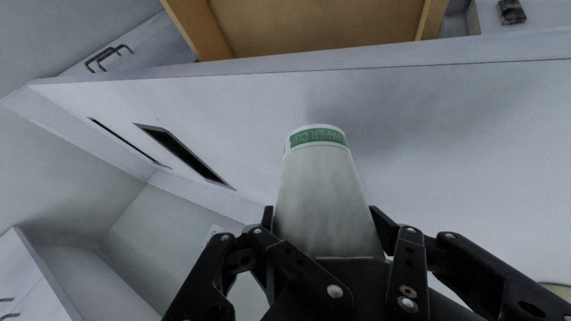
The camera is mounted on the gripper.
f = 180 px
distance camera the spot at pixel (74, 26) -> 0.759m
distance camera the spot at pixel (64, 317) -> 0.423m
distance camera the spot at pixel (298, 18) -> 0.282m
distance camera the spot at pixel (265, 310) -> 0.585m
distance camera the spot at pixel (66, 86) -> 0.494m
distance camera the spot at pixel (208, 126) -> 0.354m
